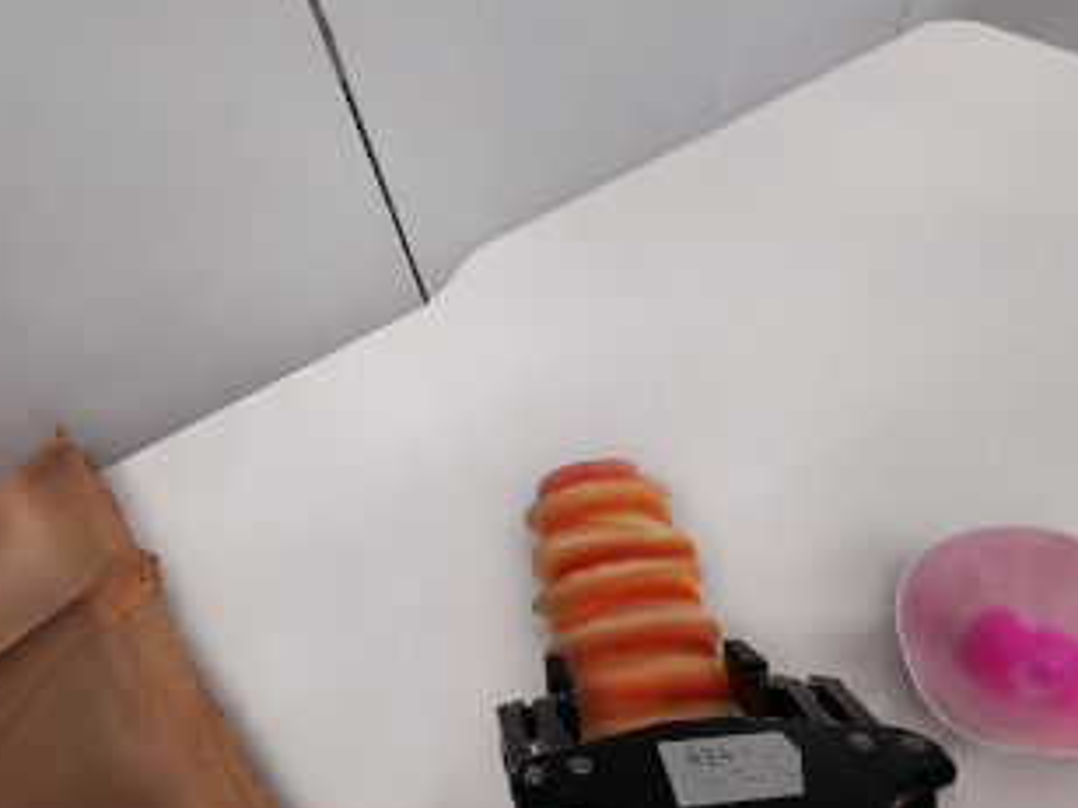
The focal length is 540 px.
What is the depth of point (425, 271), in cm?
34.9
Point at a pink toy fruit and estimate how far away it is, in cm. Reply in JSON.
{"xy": [992, 648], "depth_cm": 15.3}
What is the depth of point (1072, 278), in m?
0.267
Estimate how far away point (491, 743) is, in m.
0.205
